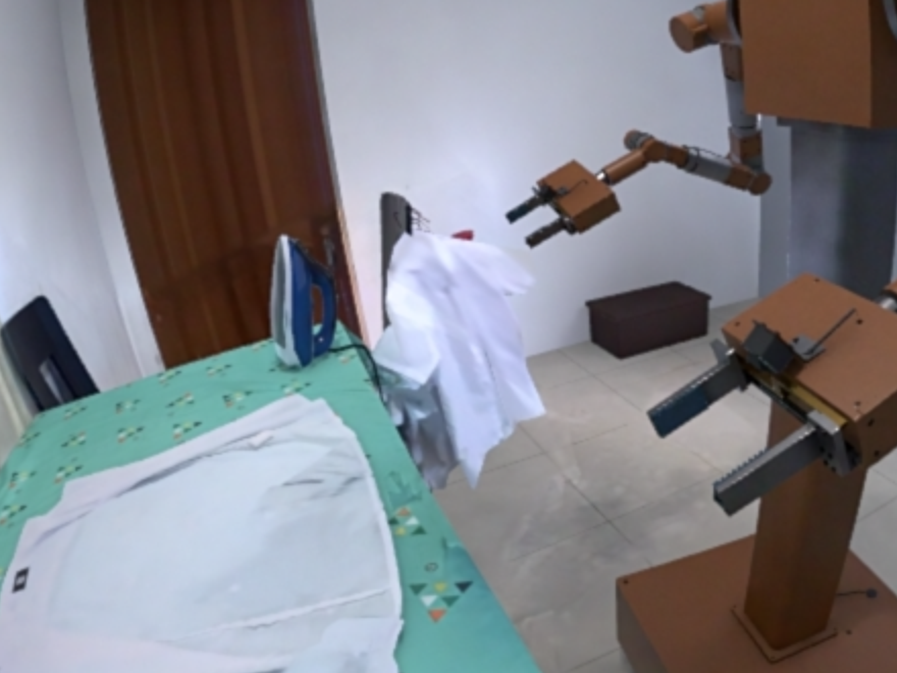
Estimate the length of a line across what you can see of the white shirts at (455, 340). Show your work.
Actual size ≈ 58.9 cm
Endpoints: (448, 236), (464, 474)
Size in the image = √((464 - 448)² + (474 - 236)²) = 239 px
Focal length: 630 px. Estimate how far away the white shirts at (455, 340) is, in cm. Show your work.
Distance = focal length × actual size / size in the image = 630 × 58.9 / 239 = 155.3 cm
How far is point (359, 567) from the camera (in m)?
0.64
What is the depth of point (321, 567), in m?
0.65
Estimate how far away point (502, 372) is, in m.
1.59
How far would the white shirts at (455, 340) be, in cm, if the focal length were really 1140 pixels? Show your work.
Distance = focal length × actual size / size in the image = 1140 × 58.9 / 239 = 280.9 cm
